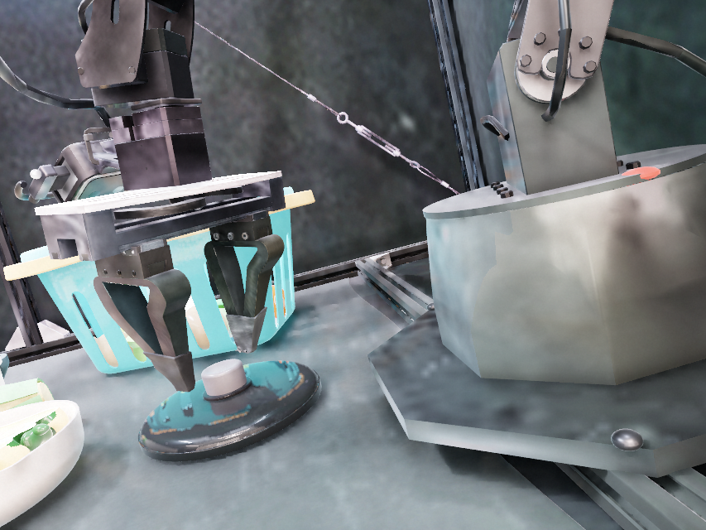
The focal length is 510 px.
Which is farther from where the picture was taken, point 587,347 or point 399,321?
point 399,321

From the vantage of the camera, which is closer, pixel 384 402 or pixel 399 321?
pixel 384 402

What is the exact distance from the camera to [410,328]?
12.31 inches

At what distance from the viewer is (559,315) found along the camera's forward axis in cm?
19.5

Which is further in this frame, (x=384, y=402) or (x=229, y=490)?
(x=384, y=402)

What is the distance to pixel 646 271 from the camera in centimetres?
18.6

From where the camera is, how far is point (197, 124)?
28.1 cm

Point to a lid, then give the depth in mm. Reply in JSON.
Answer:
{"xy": [276, 393], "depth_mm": 293}

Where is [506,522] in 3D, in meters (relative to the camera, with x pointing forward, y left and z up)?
(0.172, -0.051, -0.086)

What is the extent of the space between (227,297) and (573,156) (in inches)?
8.96

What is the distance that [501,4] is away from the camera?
511 millimetres

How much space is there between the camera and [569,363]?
19.8cm

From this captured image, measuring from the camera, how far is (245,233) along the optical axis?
12.49 inches

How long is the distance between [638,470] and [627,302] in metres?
0.059

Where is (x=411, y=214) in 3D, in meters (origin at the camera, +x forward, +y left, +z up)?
(0.692, -0.079, 0.069)

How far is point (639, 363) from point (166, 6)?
0.281 meters

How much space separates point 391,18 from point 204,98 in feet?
0.857

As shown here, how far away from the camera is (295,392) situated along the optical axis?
29.4 centimetres
